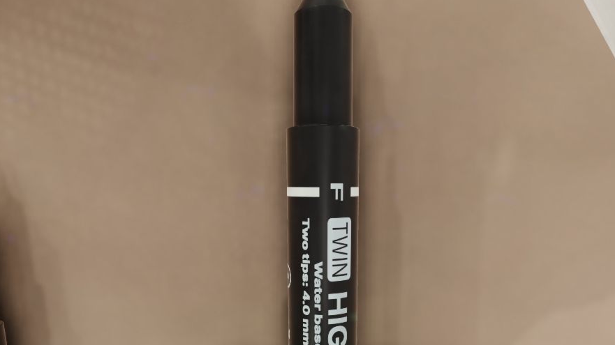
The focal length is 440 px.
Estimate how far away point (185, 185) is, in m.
0.079
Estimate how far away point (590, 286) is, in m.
0.082
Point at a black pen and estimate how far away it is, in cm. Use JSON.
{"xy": [315, 299], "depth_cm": 6.1}
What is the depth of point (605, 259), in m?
0.081
